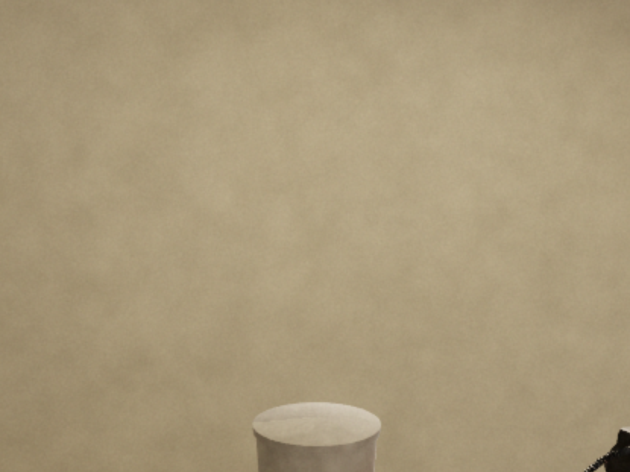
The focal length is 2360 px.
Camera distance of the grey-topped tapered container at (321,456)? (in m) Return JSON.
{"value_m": 2.5}

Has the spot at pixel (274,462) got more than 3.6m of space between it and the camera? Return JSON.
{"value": false}

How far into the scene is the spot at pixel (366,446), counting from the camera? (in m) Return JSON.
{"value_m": 2.5}

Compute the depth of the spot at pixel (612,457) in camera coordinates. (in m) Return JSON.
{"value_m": 2.8}

